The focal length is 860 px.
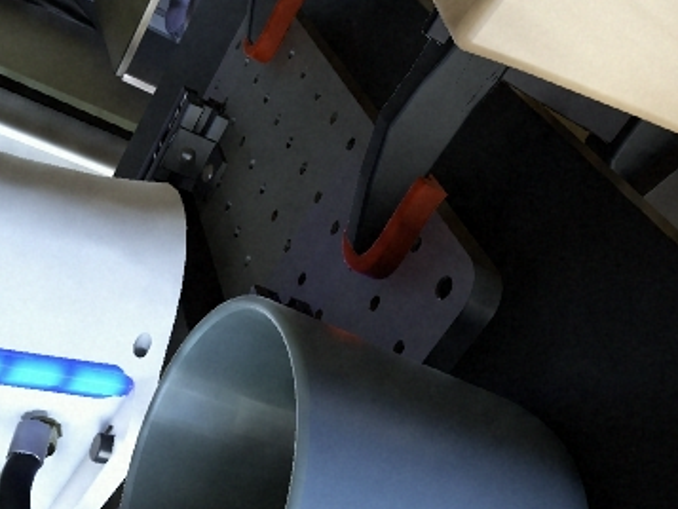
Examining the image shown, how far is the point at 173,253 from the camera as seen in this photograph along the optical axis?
0.374 m

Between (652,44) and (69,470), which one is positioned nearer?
(652,44)

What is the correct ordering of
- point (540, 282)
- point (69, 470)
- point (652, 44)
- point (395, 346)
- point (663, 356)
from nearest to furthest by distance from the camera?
point (652, 44)
point (663, 356)
point (540, 282)
point (395, 346)
point (69, 470)

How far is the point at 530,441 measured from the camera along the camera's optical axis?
205 mm

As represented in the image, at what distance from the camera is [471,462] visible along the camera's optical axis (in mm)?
185

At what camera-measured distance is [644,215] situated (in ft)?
0.747

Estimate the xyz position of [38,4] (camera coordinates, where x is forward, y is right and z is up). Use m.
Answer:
(1.680, -0.570, 0.471)

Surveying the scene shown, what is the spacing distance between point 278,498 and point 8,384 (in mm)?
154

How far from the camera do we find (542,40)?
158 mm

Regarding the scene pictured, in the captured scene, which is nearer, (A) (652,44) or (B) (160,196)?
(A) (652,44)

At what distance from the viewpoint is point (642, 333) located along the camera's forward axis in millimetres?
214

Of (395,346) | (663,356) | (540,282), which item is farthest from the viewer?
(395,346)

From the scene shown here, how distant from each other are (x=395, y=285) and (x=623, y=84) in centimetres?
13.3

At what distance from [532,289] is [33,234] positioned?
20.7 centimetres

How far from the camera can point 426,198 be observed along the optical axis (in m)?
0.281

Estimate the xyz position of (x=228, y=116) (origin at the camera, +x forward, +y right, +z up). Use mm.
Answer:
(476, -60, 74)

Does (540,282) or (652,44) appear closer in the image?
(652,44)

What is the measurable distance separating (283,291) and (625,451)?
17.9cm

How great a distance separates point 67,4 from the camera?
1711mm

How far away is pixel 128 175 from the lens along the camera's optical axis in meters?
0.657

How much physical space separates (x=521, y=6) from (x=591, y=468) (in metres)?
0.116

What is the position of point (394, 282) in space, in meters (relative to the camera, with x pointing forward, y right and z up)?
(0.291, 0.018, -0.009)

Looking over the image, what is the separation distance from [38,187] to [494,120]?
0.632ft
